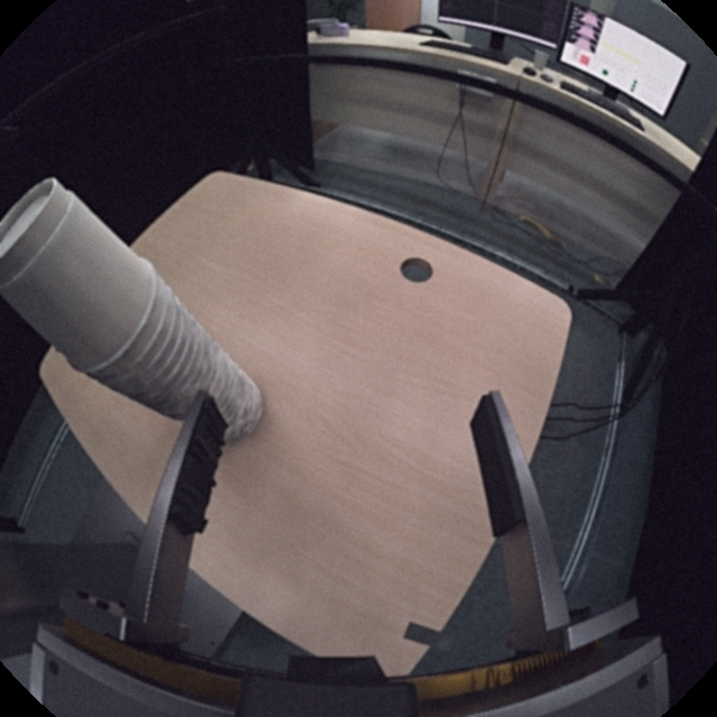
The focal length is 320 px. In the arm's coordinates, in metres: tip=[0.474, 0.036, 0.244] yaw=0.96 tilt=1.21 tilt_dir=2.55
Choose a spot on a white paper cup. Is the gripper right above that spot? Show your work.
White paper cup: pixel (43, 229)
Spot straight below the gripper: (362, 470)
Offset right in the picture ≈ -0.134 m
Offset up in the picture ≈ 0.057 m
Picture right, in the arm's axes = (cos(yaw), sin(yaw)) = (cos(0.96), sin(0.96)) = (0.574, 0.819)
Picture up, in the arm's axes = (-sin(yaw), cos(yaw)) = (-0.819, 0.574)
Move = offset right × picture right + offset up × picture up = -0.134 × (0.574, 0.819) + 0.057 × (-0.819, 0.574) = (-0.124, -0.077) m
New position = tip + move = (0.474, 0.036) + (-0.124, -0.077) = (0.350, -0.041) m
Length of the move = √((-0.124)² + (-0.077)²) = 0.146 m
Lined up (within 0.02 m)? 0.146 ≥ 0.02, so no
